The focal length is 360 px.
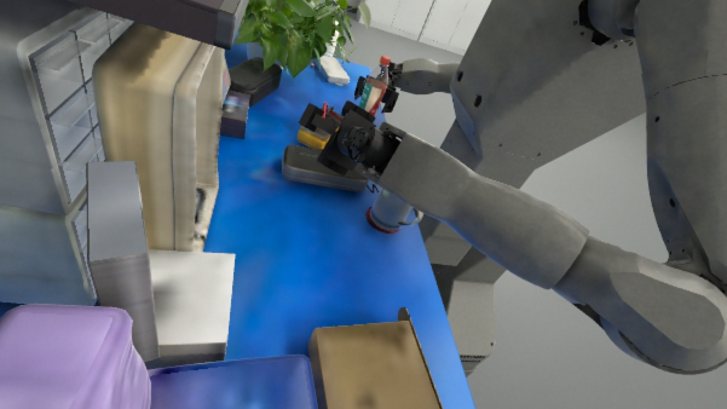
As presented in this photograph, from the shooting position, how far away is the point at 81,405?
0.774 feet

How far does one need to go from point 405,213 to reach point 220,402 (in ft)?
1.674

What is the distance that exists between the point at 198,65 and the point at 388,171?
28.2cm

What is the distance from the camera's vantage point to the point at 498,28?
69.6 cm

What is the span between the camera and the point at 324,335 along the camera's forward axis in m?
0.530

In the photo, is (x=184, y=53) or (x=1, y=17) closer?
(x=1, y=17)

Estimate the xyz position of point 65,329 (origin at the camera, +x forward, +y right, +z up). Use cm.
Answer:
(26.1, -21.8, -9.2)

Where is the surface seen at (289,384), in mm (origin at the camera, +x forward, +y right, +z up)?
(421, -87, -212)

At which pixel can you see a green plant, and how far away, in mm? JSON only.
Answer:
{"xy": [273, 39], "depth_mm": 1028}

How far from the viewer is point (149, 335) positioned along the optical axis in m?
0.366

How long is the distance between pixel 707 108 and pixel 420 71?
0.836 meters

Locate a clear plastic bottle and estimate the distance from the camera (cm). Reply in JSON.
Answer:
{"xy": [371, 99], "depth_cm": 104.5}

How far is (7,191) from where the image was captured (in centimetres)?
35.1

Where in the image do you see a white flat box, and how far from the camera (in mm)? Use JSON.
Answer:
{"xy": [332, 74], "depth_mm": 1301}

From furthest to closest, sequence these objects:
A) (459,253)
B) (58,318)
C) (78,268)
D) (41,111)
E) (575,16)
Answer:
(459,253)
(575,16)
(78,268)
(41,111)
(58,318)

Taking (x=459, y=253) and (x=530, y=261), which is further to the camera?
(x=459, y=253)

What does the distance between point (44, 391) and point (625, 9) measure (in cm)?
81.3

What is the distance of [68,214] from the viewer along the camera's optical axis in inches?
15.22

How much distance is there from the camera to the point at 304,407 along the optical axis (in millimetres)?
408

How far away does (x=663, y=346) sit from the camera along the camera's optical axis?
0.383 m

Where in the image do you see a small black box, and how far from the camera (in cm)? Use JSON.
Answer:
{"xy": [236, 109], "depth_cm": 88.8}
